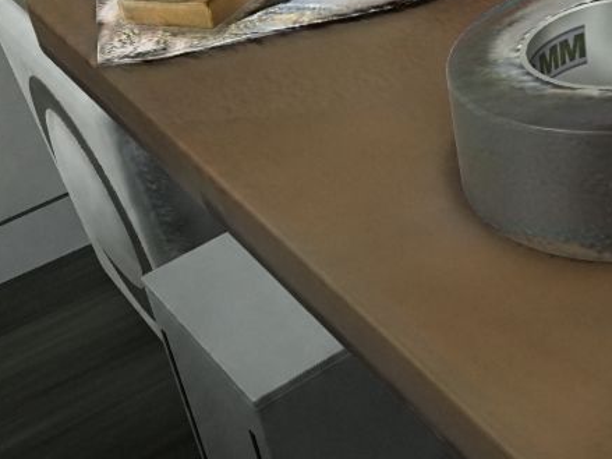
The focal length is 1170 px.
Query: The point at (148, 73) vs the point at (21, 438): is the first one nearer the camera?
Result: yes
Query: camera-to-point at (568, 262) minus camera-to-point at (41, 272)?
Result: about -142.6 cm
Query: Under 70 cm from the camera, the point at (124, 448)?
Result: no
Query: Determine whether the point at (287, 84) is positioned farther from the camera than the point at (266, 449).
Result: no
